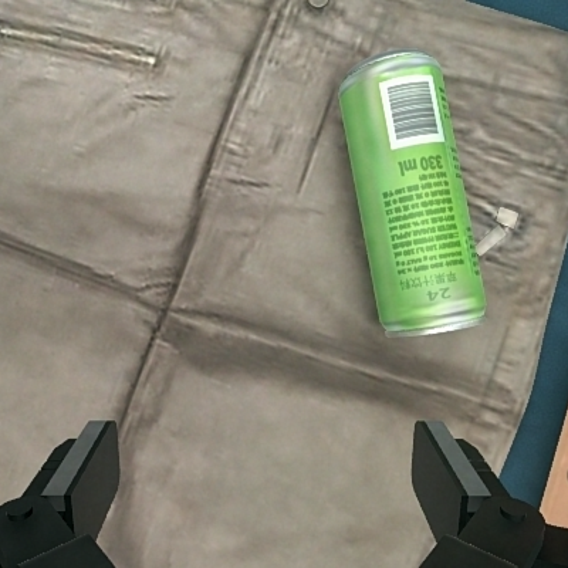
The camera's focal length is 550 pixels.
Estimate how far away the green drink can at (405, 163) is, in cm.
28.2
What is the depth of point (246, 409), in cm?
32.9
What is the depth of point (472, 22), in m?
0.334
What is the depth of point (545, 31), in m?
0.333
